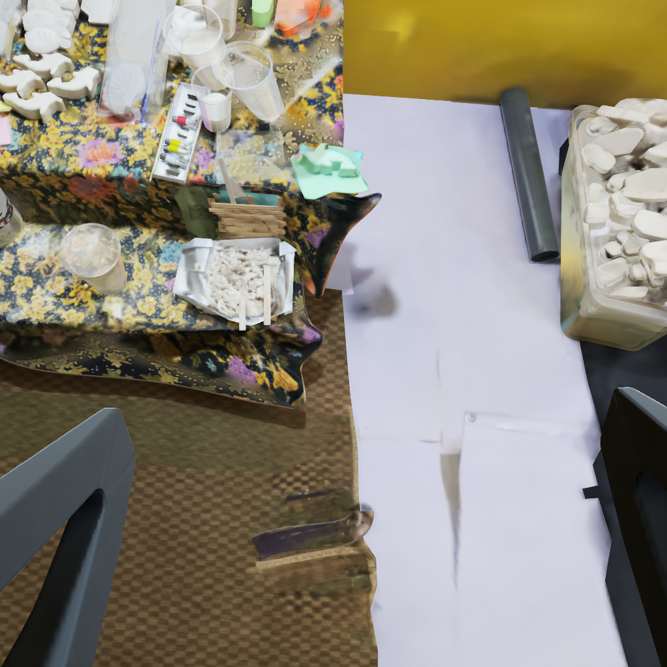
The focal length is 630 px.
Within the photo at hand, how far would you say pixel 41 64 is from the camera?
0.927m

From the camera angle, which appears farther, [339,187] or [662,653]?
[339,187]

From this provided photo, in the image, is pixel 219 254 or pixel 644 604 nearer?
pixel 644 604

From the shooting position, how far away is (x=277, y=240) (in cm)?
100.8

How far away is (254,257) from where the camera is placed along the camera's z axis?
999mm

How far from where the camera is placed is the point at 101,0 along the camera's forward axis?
97.2 cm

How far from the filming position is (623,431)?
106mm

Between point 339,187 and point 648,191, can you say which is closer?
point 339,187

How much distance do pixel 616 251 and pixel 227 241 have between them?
61.9 cm

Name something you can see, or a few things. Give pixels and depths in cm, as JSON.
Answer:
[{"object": "grey pipe", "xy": [542, 233], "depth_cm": 122.9}, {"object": "tall empty clear cup", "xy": [258, 80], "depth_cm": 92.7}, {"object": "mint green slab", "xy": [309, 164], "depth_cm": 92.9}, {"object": "white tray", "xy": [197, 286], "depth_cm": 98.9}]

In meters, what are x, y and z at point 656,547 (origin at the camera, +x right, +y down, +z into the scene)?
(0.050, 0.033, 0.098)

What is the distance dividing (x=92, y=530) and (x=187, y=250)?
0.908 metres

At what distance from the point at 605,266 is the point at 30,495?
1029 millimetres

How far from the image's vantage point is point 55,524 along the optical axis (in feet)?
0.304

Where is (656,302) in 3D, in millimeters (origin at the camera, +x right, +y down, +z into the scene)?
(515, -49, 1004)

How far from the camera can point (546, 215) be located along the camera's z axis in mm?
1240

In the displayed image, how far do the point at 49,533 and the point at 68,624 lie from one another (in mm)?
19

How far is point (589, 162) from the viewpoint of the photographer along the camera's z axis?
1034 mm
